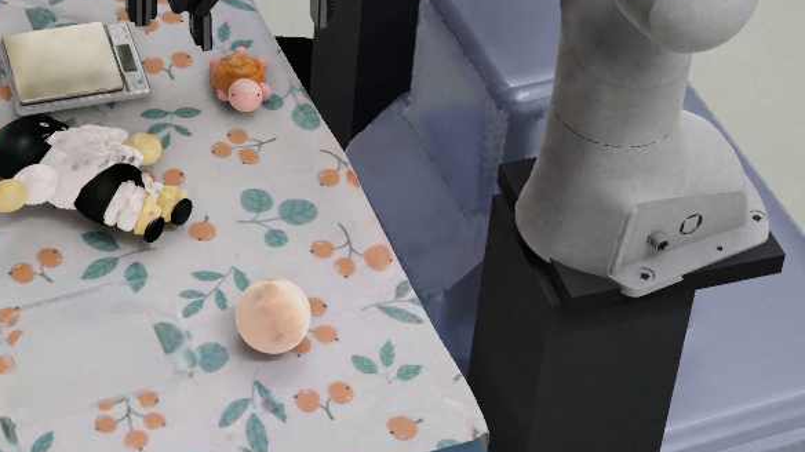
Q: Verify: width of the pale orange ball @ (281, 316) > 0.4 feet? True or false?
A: false
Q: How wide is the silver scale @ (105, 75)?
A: 0.4 feet
